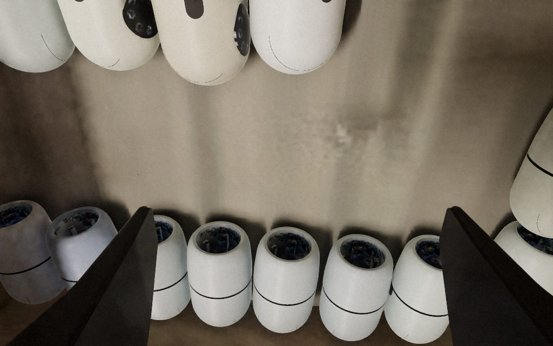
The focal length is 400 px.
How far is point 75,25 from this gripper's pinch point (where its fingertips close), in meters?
0.25

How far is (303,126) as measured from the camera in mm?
373

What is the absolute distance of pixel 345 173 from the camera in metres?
0.40

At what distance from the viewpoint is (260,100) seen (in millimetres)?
359

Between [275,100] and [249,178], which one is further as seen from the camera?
[249,178]

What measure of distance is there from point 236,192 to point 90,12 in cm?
21.6

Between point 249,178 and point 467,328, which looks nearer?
point 467,328

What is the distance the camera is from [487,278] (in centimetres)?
8.1

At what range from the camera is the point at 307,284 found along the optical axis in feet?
1.28

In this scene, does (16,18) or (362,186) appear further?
(362,186)

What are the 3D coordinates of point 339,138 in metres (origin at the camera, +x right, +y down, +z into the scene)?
(0.060, -0.032, 0.373)

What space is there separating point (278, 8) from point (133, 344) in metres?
0.22

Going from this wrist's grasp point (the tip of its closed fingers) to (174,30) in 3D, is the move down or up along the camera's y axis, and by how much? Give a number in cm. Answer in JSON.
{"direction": "up", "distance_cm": 10.9}

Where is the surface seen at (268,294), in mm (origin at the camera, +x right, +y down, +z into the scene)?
(-8, 122, 397)

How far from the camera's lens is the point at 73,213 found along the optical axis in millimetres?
429

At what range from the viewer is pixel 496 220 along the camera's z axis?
41.0 centimetres

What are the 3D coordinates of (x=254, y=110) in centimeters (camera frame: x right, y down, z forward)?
(-2.0, -5.7, 36.4)

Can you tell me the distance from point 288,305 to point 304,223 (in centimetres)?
8.7

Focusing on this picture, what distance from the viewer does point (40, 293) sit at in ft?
1.43

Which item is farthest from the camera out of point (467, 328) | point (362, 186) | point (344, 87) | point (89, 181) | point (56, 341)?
point (89, 181)

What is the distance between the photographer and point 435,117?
1.169 ft

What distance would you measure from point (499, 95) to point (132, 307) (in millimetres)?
347

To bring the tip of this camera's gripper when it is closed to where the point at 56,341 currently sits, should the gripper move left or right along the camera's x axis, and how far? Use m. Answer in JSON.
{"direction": "left", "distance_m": 0.042}

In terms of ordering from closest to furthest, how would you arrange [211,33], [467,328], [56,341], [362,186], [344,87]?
[56,341]
[467,328]
[211,33]
[344,87]
[362,186]

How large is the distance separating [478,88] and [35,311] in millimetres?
533

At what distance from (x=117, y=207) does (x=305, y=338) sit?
0.26m

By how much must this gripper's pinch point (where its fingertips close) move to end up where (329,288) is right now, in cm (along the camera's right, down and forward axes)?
(4.8, 10.4, 30.0)
